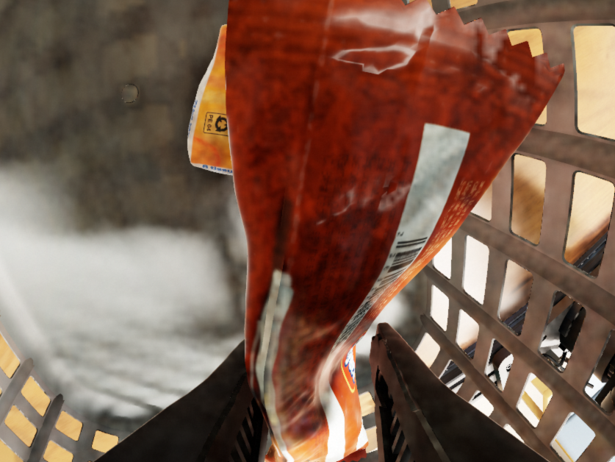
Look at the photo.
- In terms of depth, which comes first from the camera: the red snack bar packet seen at (417, 101) or the spot at (138, 168)?
- the red snack bar packet seen at (417, 101)
- Need to know the nearer one: the spot at (402, 102) or the spot at (472, 226).
- the spot at (402, 102)
- Camera distance of the spot at (492, 355)?
- 22.8 cm
- distance camera the spot at (403, 320)
- 17.8 cm
